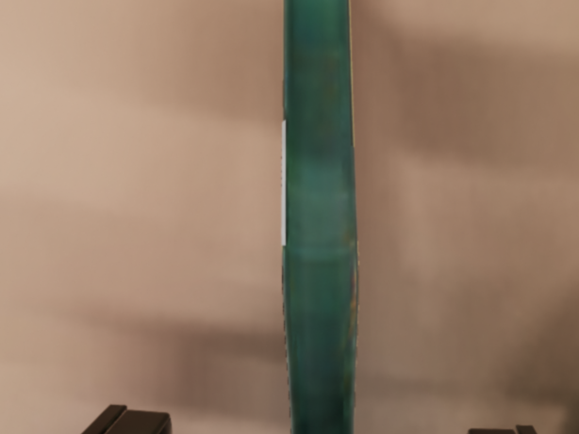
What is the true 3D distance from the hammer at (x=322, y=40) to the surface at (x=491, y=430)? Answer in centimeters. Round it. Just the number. 10
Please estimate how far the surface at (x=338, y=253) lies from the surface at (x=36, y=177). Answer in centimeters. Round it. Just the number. 10
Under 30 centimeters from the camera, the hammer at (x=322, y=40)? yes
